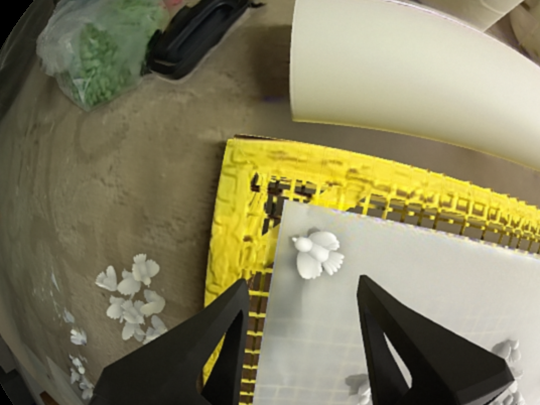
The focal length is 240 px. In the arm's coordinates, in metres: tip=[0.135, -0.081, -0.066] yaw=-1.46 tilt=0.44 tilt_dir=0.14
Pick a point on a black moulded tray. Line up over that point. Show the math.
Black moulded tray: pixel (184, 44)
Going straight down, the gripper lands at: (303, 273)
Error right in the image ≈ -0.119 m
Error up in the image ≈ 0.217 m
Image right, in the arm's axes = (cos(yaw), sin(yaw)) = (cos(-1.46), sin(-1.46)) = (0.111, -0.994)
Image up, in the arm's axes = (-sin(yaw), cos(yaw)) = (0.994, 0.111)
Move = error right * image right + error up * image up = -0.119 * (0.111, -0.994) + 0.217 * (0.994, 0.111) = (0.202, 0.142) m
Target = tip + move = (0.135, -0.081) + (0.202, 0.142) = (0.337, 0.061) m
Length of the move = sqrt(0.202^2 + 0.142^2) = 0.247 m
Lined up before the move (within 0.02 m)? 0.247 >= 0.02, so no
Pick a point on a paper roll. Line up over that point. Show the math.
Paper roll: pixel (410, 84)
Going straight down, the gripper lands at: (303, 273)
Error right in the image ≈ 0.061 m
Error up in the image ≈ 0.101 m
Image right, in the arm's axes = (cos(yaw), sin(yaw)) = (cos(-1.46), sin(-1.46)) = (0.111, -0.994)
Image up, in the arm's axes = (-sin(yaw), cos(yaw)) = (0.994, 0.111)
Move = error right * image right + error up * image up = 0.061 * (0.111, -0.994) + 0.101 * (0.994, 0.111) = (0.107, -0.049) m
Target = tip + move = (0.135, -0.081) + (0.107, -0.049) = (0.242, -0.130) m
Length of the move = sqrt(0.107^2 + (-0.049)^2) = 0.118 m
Lined up before the move (within 0.02 m)? 0.118 >= 0.02, so no
